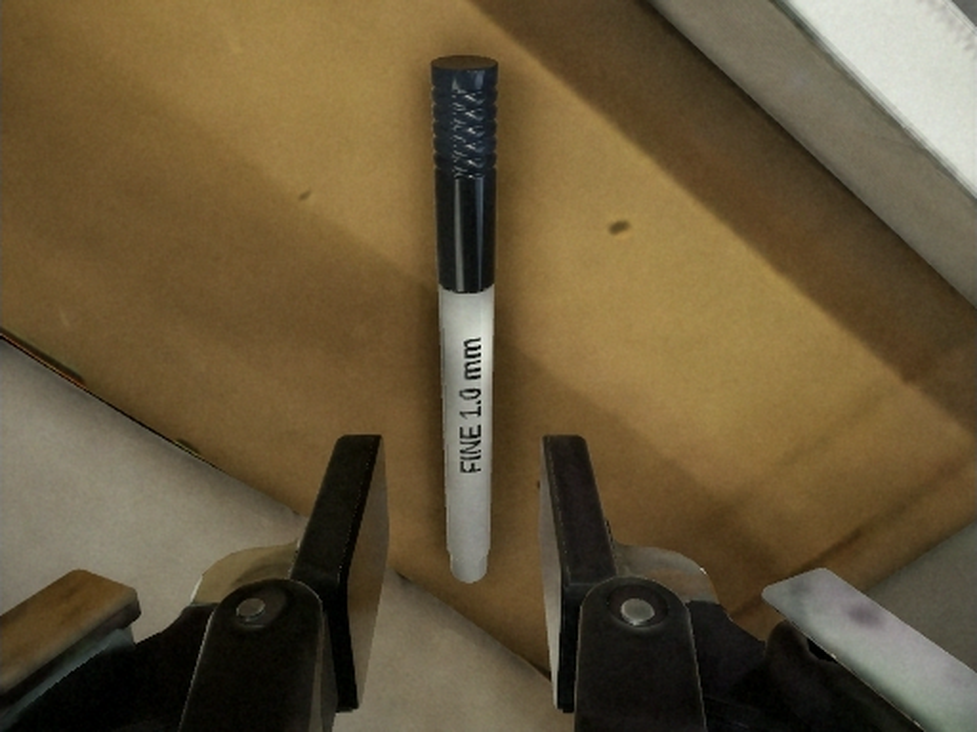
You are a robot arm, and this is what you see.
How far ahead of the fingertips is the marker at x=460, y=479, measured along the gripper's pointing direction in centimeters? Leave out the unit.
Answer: 5.3
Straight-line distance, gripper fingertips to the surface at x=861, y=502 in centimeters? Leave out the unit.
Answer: 11.2
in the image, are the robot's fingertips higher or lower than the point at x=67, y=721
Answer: higher
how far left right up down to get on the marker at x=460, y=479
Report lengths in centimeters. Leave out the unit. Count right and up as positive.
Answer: (-0.3, -3.4)
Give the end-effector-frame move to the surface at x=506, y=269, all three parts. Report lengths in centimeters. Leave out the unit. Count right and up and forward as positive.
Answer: (0.8, 1.7, 5.8)
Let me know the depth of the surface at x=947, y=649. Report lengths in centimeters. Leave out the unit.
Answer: 16.9
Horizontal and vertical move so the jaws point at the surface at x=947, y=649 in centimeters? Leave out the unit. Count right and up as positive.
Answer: (10.0, -5.3)
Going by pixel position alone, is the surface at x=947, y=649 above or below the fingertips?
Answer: below
